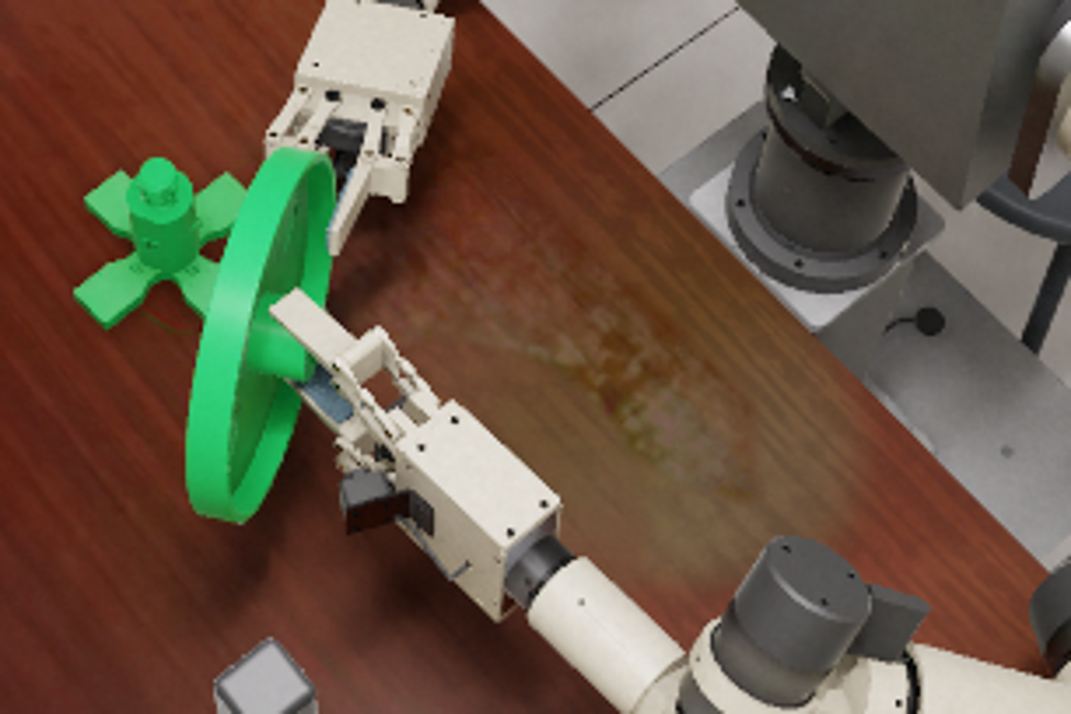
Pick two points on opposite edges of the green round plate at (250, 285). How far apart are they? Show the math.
Real size ~ 19.5 cm
Opposite edges: (222, 517), (303, 151)
Apparent size = sqrt((303 - 222)**2 + (517 - 151)**2) = 375 px
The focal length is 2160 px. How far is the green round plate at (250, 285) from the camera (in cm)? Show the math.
Distance = focal length * real size / apparent size = 2160 * 19.5 / 375 = 112.3 cm
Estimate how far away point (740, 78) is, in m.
2.465
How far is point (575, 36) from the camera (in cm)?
247.4
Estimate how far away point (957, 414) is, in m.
1.926
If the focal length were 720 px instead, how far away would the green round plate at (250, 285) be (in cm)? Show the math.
Distance = focal length * real size / apparent size = 720 * 19.5 / 375 = 37.4 cm
